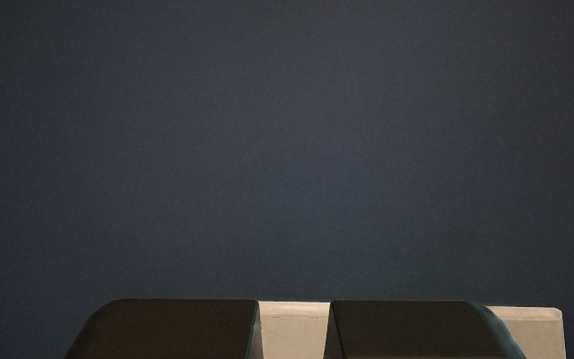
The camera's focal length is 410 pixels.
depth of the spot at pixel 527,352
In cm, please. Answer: 16.3
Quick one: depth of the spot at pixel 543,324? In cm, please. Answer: 16.4
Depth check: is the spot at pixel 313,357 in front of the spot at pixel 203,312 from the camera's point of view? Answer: no
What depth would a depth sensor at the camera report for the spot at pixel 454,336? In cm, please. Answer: 4.4
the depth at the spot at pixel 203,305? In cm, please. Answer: 4.8
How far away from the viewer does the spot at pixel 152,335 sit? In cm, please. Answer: 4.4
